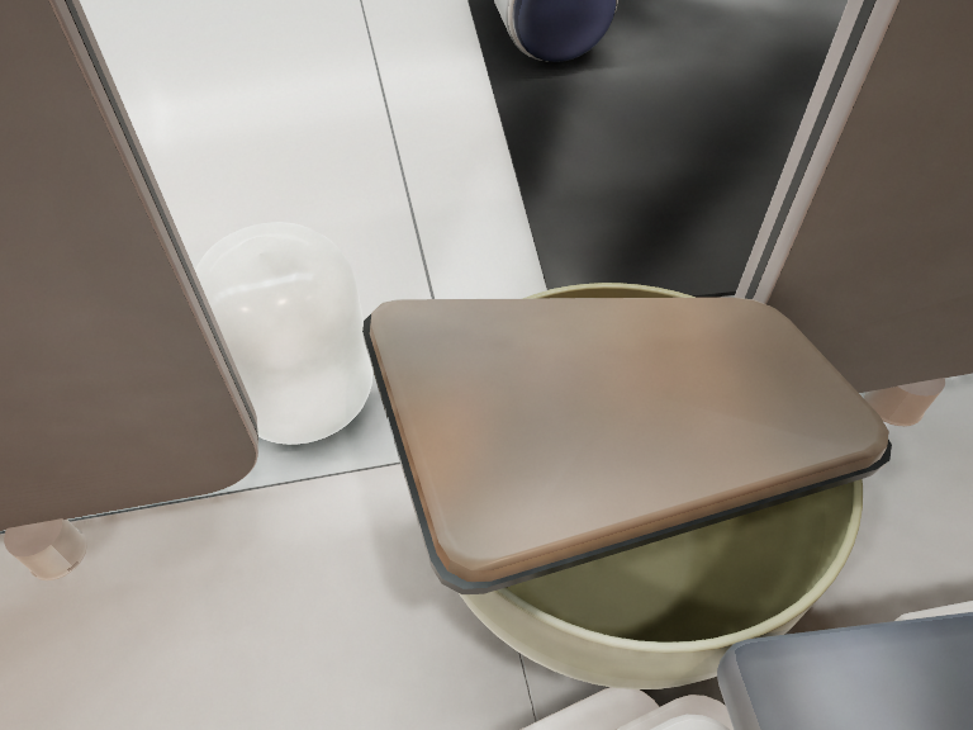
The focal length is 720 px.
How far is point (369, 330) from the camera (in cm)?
25.6
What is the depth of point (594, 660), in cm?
21.3
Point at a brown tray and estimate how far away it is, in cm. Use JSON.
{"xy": [479, 434], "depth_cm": 21.8}
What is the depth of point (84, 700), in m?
0.28
